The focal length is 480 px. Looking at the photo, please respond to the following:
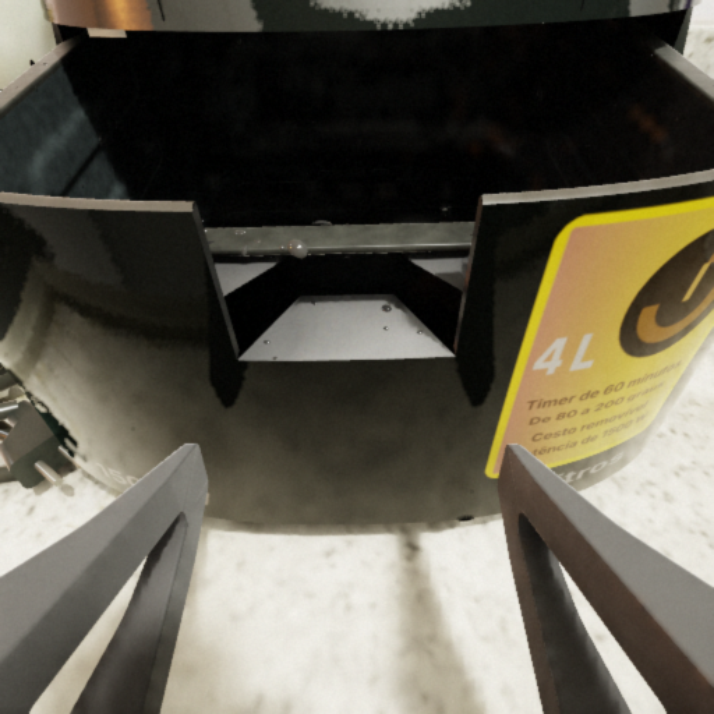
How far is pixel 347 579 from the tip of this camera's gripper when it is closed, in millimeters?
71

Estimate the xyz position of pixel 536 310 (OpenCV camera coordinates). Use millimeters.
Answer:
(35, -9, 93)

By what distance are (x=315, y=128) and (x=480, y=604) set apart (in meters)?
0.274

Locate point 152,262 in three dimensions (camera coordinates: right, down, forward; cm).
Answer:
(-3.6, -1.7, 8.4)

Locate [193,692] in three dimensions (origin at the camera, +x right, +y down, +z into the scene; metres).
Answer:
(-0.048, 0.098, 0.140)

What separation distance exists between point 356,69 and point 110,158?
14.9 cm

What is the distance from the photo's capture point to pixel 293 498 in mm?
142

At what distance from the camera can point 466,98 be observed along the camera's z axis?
0.940ft

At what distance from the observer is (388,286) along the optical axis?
0.113m

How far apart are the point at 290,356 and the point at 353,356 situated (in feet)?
0.044

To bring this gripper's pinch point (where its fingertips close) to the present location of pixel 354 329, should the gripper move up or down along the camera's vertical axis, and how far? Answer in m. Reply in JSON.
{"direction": "up", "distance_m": 0.031}

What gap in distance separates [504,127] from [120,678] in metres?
0.309

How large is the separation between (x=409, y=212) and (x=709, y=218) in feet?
0.624

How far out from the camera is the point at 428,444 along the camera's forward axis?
123 millimetres

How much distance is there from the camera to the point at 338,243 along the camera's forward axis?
0.097 meters

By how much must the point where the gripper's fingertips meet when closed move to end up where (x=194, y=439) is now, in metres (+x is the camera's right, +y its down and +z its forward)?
(-0.041, -0.003, 0.012)

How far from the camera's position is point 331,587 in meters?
0.161

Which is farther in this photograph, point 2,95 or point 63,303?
point 2,95

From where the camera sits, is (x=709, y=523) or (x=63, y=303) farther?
(x=709, y=523)

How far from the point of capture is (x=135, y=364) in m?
0.106

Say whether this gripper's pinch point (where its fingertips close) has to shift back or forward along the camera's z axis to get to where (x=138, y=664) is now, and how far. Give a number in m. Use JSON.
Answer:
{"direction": "back", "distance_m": 0.025}

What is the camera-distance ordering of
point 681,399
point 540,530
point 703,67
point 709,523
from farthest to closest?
point 703,67 → point 681,399 → point 709,523 → point 540,530

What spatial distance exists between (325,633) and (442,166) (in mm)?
260

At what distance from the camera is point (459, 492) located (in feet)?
0.463

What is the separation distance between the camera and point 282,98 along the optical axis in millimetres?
288

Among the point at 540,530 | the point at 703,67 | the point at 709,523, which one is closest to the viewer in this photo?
the point at 540,530

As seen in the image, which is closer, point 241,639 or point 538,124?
point 241,639
